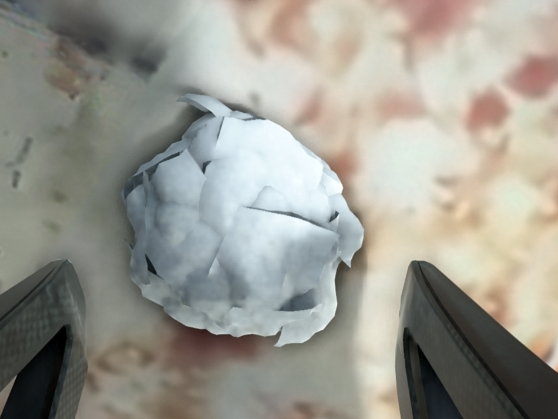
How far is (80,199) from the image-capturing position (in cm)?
11.8

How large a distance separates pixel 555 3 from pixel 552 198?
4.4 cm

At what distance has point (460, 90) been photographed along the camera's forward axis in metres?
0.11

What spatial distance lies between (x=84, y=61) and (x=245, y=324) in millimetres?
70

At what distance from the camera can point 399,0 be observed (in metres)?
0.11

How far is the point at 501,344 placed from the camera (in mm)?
66

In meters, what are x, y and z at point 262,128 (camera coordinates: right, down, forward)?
(-0.003, -0.016, 0.095)

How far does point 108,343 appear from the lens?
12.4 centimetres

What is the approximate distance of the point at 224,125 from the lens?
0.10 m

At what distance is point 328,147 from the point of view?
11.6 centimetres

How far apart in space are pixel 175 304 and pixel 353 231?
42 millimetres

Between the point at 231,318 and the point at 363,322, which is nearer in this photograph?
the point at 231,318

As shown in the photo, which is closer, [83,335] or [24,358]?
[24,358]

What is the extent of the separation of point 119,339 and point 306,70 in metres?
0.08

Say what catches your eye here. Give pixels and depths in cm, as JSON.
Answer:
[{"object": "white tissue wad", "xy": [260, 252], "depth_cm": 9.6}]

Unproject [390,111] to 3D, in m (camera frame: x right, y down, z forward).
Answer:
(0.026, -0.023, 0.115)

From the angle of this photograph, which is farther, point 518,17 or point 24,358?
point 518,17

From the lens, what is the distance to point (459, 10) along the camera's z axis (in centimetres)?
11.2
